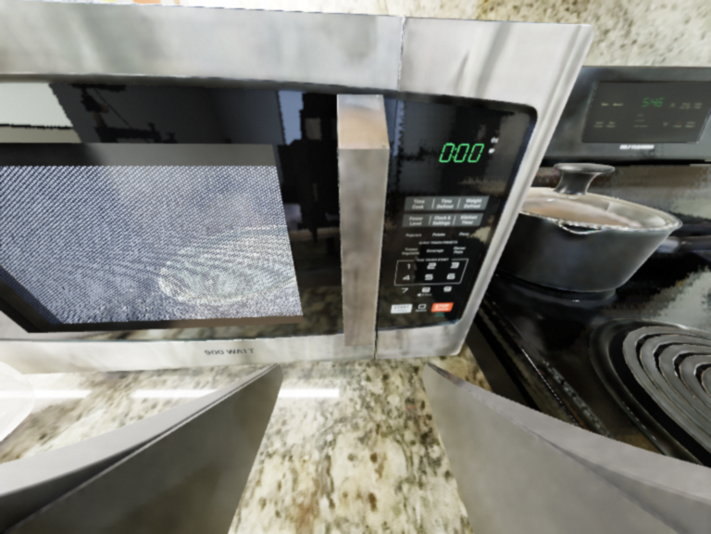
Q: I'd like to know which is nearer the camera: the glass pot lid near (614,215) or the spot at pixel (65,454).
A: Closer: the spot at pixel (65,454)
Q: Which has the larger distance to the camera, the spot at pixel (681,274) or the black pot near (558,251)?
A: the spot at pixel (681,274)
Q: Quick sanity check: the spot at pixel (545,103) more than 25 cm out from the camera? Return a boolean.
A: false
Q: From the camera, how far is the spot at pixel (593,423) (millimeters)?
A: Depth: 155 mm.
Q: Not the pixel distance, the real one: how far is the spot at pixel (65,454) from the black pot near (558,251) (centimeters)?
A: My estimate is 36.6 cm.
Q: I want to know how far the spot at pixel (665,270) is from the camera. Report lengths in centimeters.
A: Approximately 33.8 cm.
